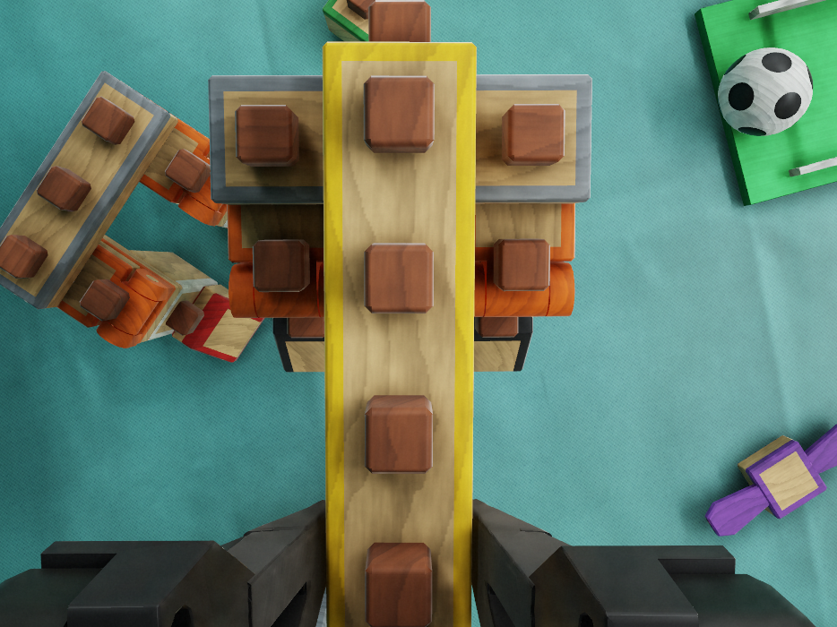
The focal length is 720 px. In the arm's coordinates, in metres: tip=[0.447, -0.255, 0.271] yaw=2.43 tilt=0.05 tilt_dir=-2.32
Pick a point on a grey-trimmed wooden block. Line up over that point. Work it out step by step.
Grey-trimmed wooden block: at (72, 232)
Where the gripper would land: (402, 380)
Error right in the picture ~ -0.132 m
Error up in the picture ~ 0.079 m
Picture right, in the arm's axes = (cos(yaw), sin(yaw)) = (cos(2.43), sin(2.43)) = (-0.757, 0.653)
Picture up, in the arm's axes = (-sin(yaw), cos(yaw)) = (-0.653, -0.757)
Move = error right * picture right + error up * picture up = -0.132 * (-0.757, 0.653) + 0.079 * (-0.653, -0.757) = (0.048, -0.146) m
Target = tip + move = (0.447, -0.255) + (0.048, -0.146) = (0.495, -0.401) m
Distance to move = sqrt(0.048**2 + (-0.146)**2) = 0.154 m
Lined up already (within 0.02 m)? 0.154 >= 0.02, so no
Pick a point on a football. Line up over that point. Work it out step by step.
Football: at (764, 93)
Where the gripper would land: (402, 380)
Error right in the picture ~ 0.176 m
Error up in the picture ~ 0.149 m
Picture right, in the arm's axes = (cos(yaw), sin(yaw)) = (cos(2.43), sin(2.43)) = (-0.757, 0.653)
Picture up, in the arm's axes = (-sin(yaw), cos(yaw)) = (-0.653, -0.757)
Move = error right * picture right + error up * picture up = 0.176 * (-0.757, 0.653) + 0.149 * (-0.653, -0.757) = (-0.231, 0.002) m
Target = tip + move = (0.447, -0.255) + (-0.231, 0.002) = (0.216, -0.253) m
Distance to move = sqrt((-0.231)**2 + 0.002**2) = 0.231 m
Lined up already (within 0.02 m)? 0.231 >= 0.02, so no
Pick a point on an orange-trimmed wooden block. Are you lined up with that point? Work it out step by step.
Orange-trimmed wooden block: at (132, 291)
Where the gripper would land: (402, 380)
Error right in the picture ~ -0.115 m
Error up in the picture ~ 0.054 m
Picture right, in the arm's axes = (cos(yaw), sin(yaw)) = (cos(2.43), sin(2.43)) = (-0.757, 0.653)
Picture up, in the arm's axes = (-sin(yaw), cos(yaw)) = (-0.653, -0.757)
Move = error right * picture right + error up * picture up = -0.115 * (-0.757, 0.653) + 0.054 * (-0.653, -0.757) = (0.052, -0.116) m
Target = tip + move = (0.447, -0.255) + (0.052, -0.116) = (0.499, -0.371) m
Distance to move = sqrt(0.052**2 + (-0.116)**2) = 0.127 m
Lined up (within 0.02 m)? 0.127 >= 0.02, so no
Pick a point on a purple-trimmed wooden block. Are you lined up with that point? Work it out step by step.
Purple-trimmed wooden block: at (794, 471)
Where the gripper would land: (402, 380)
Error right in the picture ~ 0.212 m
Error up in the picture ~ -0.045 m
Picture right, in the arm's axes = (cos(yaw), sin(yaw)) = (cos(2.43), sin(2.43)) = (-0.757, 0.653)
Picture up, in the arm's axes = (-sin(yaw), cos(yaw)) = (-0.653, -0.757)
Move = error right * picture right + error up * picture up = 0.212 * (-0.757, 0.653) + (-0.045) * (-0.653, -0.757) = (-0.131, 0.173) m
Target = tip + move = (0.447, -0.255) + (-0.131, 0.173) = (0.316, -0.082) m
Distance to move = sqrt((-0.131)**2 + 0.173**2) = 0.217 m
Lined up (within 0.02 m)? 0.217 >= 0.02, so no
